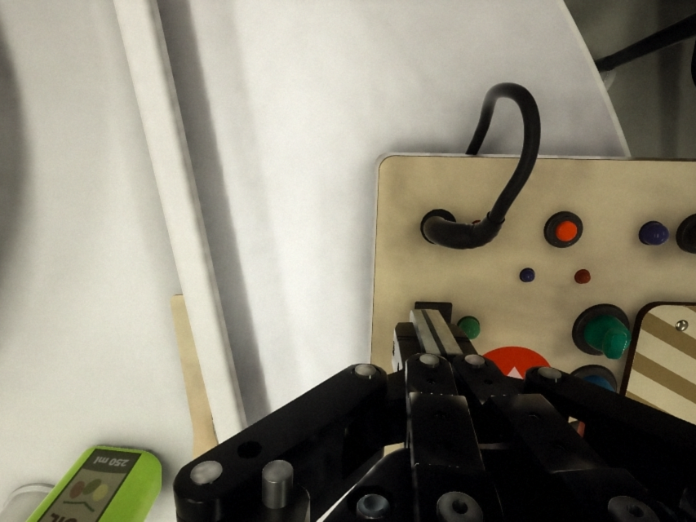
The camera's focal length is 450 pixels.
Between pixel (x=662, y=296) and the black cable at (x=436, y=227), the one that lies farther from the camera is pixel (x=662, y=296).
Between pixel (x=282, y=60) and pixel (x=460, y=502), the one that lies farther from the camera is pixel (x=282, y=60).
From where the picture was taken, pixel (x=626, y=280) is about 0.184 m away.
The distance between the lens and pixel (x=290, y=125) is 0.194 m.
